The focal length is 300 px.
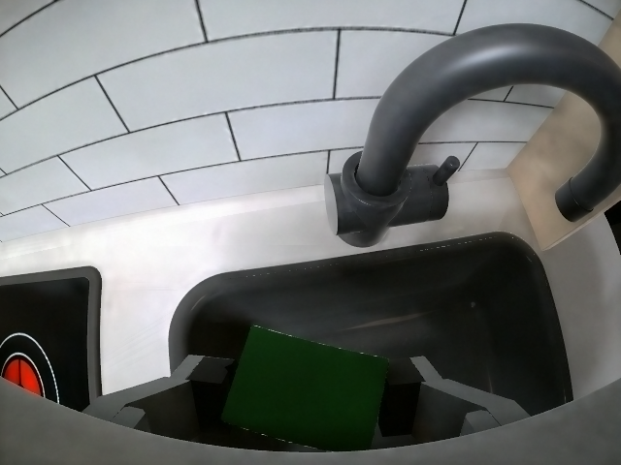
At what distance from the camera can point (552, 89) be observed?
12.4cm

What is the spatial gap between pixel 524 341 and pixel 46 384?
33.1 cm

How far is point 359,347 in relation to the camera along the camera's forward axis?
210mm

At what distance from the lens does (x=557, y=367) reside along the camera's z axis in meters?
0.14

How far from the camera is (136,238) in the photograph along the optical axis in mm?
178

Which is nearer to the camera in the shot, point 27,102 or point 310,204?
point 27,102

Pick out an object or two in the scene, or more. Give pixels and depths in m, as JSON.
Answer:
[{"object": "dark grey cylinder", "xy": [439, 201], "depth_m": 0.148}, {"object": "faucet", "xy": [412, 108], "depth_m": 0.087}, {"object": "green block", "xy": [267, 394], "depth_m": 0.065}]

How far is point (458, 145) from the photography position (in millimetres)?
171

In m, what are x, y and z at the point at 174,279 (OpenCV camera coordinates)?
(-0.081, 0.028, 0.168)

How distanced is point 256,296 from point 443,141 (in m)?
0.15

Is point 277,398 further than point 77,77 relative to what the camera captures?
No

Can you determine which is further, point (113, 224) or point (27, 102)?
point (113, 224)

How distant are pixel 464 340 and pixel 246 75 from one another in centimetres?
23.2

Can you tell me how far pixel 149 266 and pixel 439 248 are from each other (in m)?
0.18

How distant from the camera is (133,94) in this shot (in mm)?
104

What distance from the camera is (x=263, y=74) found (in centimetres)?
11.0

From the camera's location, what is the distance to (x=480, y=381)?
0.19 meters

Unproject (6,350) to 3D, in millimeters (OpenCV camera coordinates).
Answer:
(-231, 90, 135)
